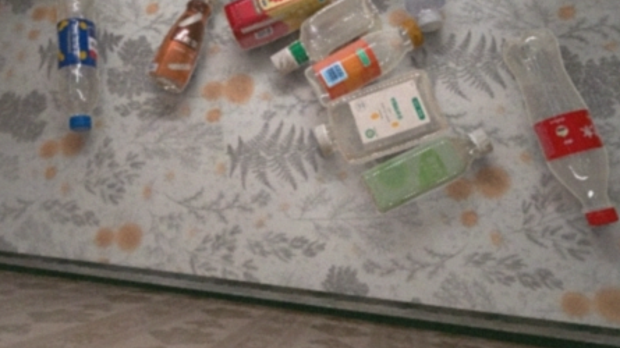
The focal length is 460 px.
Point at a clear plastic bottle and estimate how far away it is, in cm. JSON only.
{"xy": [574, 163], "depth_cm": 51.7}
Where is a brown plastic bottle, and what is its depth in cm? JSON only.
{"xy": [186, 32], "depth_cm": 67.7}
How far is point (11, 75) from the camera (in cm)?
78.9
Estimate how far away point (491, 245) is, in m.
0.56
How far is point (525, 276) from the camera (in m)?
0.55
